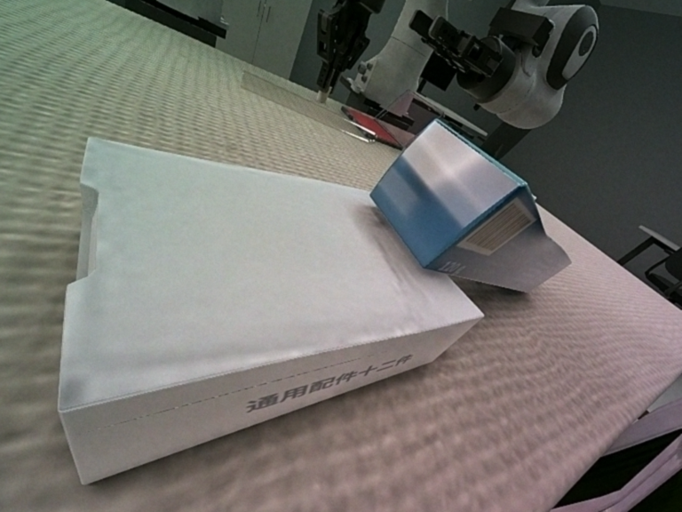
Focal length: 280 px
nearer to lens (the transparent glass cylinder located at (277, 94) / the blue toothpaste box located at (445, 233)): blue toothpaste box
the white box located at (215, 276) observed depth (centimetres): 7.3
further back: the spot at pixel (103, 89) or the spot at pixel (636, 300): spot at pixel (636, 300)
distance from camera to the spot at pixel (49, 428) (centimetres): 7.0
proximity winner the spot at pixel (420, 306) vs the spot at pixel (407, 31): spot at pixel (420, 306)
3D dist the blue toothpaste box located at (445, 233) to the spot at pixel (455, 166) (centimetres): 2.8
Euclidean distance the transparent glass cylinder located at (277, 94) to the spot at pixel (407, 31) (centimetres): 50.3
